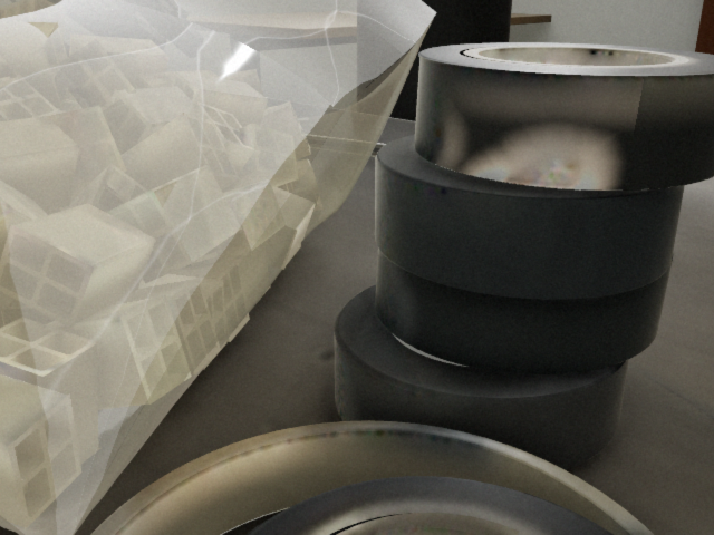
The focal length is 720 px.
Prompt: Camera-wise, the point at column 652, row 124 or the point at column 189, row 373, which is closer? Return JSON.
Response: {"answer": "point at column 652, row 124"}

Prompt: Camera-wise, the point at column 314, row 482 or the point at column 498, row 511, which is closer? Return JSON.
Response: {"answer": "point at column 498, row 511"}

Prompt: Camera-wise, the point at column 531, row 483 or the point at column 411, row 142, which is closer? Return JSON.
Response: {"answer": "point at column 531, row 483"}

Prompt: What depth would a depth sensor at the camera report for the point at column 420, row 483 (millimeters)? Return JSON.
Response: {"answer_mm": 106}

Prompt: If I drew a straight line from the point at column 652, row 124 to the point at column 314, row 482, how long would it be (millimeters)? Return JSON.
Response: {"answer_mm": 82}

Prompt: Let me check the distance from the point at column 498, row 511 to the point at column 411, row 142. In millimeters, please. Return JSON.
Response: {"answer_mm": 82}

